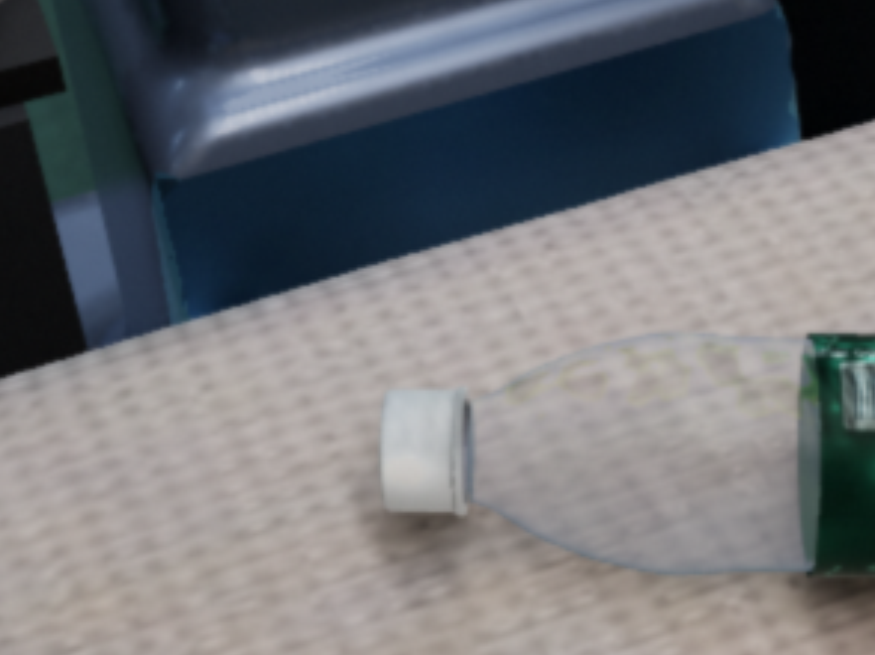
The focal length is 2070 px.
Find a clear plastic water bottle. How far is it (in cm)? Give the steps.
Location: (733, 421)
Edges: (873, 334), (873, 577)
Span in the image = 577 - 334 = 243 px
True span ≈ 6.2 cm
Distance = focal length × true span / span in the image = 2070 × 6.2 / 243 = 52.8 cm
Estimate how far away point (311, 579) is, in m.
0.560
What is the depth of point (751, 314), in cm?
62.4
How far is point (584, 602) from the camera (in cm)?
55.1
